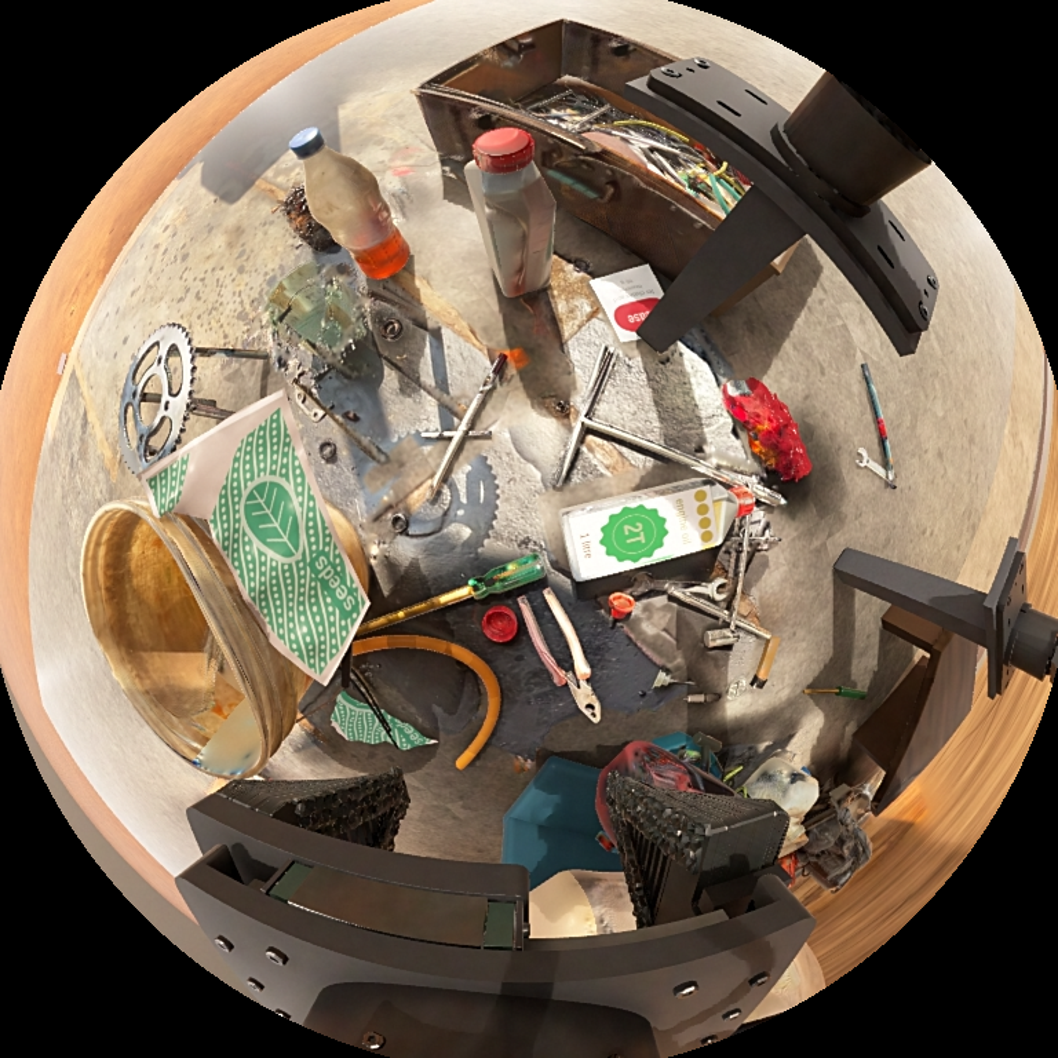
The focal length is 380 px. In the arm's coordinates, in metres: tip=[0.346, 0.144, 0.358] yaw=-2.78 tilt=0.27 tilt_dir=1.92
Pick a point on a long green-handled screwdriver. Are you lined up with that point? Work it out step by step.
Long green-handled screwdriver: pixel (522, 568)
Where the gripper would land: (522, 573)
Offset right in the image ≈ 0.000 m
Offset up in the image ≈ 0.006 m
Image right, in the arm's axes = (cos(yaw), sin(yaw)) = (cos(-2.78), sin(-2.78)) = (-0.935, -0.354)
Image up, in the arm's axes = (-sin(yaw), cos(yaw)) = (0.354, -0.935)
Move = offset right × image right + offset up × image up = 0.000 × (-0.935, -0.354) + 0.006 × (0.354, -0.935) = (0.002, -0.006) m
New position = tip + move = (0.346, 0.144) + (0.002, -0.006) = (0.348, 0.138) m
Length of the move = √(0.002² + (-0.006)²) = 0.006 m
Lined up (within 0.02 m)? 0.006 < 0.02, so yes
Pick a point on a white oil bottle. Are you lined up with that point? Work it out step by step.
White oil bottle: pixel (653, 517)
Where the gripper would land: (522, 573)
Offset right in the image ≈ 0.141 m
Offset up in the image ≈ 0.068 m
Image right, in the arm's axes = (cos(yaw), sin(yaw)) = (cos(-2.78), sin(-2.78)) = (-0.935, -0.354)
Image up, in the arm's axes = (-sin(yaw), cos(yaw)) = (0.354, -0.935)
Move = offset right × image right + offset up × image up = 0.141 × (-0.935, -0.354) + 0.068 × (0.354, -0.935) = (-0.108, -0.113) m
New position = tip + move = (0.346, 0.144) + (-0.108, -0.113) = (0.238, 0.031) m
Length of the move = √((-0.108)² + (-0.113)²) = 0.156 m
Lined up (within 0.02 m)? 0.156 ≥ 0.02, so no
